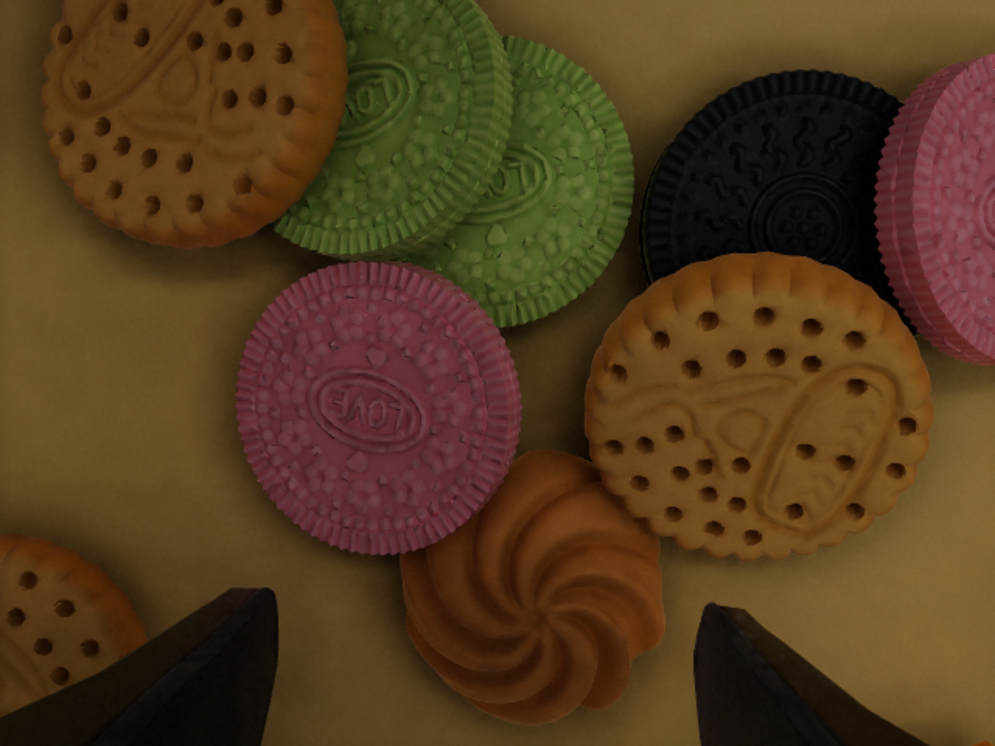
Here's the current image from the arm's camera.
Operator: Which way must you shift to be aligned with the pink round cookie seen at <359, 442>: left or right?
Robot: Left.
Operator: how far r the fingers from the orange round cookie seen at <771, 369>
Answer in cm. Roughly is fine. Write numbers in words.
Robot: Five centimetres.
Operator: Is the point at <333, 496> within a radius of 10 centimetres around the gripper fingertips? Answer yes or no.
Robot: Yes.
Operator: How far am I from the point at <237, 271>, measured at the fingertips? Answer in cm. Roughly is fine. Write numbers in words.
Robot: Seven centimetres.
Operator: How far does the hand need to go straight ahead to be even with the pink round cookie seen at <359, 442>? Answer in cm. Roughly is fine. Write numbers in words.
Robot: Three centimetres.
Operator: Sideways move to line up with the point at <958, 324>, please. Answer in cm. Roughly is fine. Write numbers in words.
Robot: Right: six centimetres.
